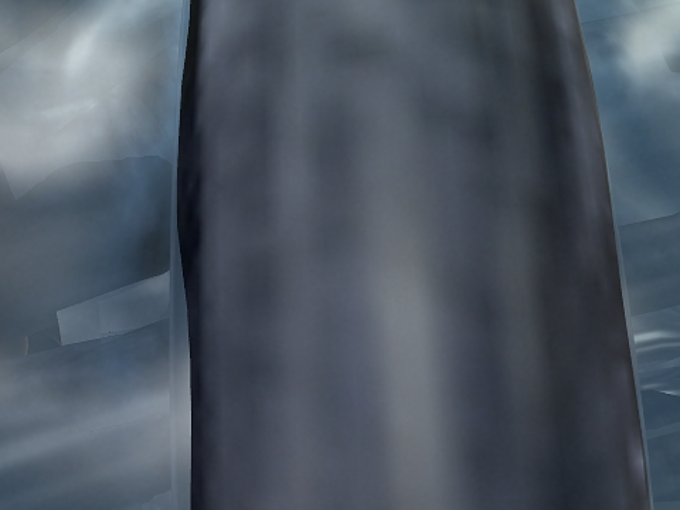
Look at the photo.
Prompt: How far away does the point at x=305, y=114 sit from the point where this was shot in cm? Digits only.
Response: 6.3

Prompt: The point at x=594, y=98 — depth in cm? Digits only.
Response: 7.7

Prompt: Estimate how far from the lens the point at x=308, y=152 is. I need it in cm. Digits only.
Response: 6.2

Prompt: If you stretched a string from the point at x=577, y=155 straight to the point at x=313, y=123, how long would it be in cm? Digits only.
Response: 2.4

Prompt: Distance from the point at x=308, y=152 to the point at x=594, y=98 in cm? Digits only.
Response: 3.2

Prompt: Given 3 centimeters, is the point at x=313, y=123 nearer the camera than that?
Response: no

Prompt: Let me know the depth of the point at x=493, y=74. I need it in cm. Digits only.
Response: 6.4

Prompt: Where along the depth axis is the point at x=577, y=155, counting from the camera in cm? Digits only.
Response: 6.7

